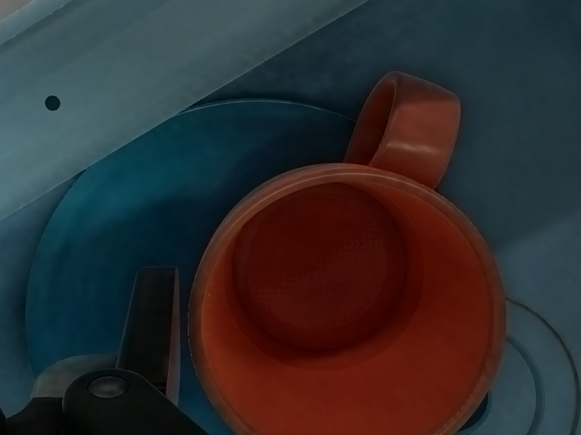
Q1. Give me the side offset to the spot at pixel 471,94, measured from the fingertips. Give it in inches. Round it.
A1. 1 right

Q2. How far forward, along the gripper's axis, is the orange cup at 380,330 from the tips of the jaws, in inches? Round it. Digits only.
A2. 1

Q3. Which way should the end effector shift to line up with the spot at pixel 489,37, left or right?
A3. right

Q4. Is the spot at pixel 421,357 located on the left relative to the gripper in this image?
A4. no

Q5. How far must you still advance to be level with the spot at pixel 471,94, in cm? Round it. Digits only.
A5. 4

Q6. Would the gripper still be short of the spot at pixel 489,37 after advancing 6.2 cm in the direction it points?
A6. no

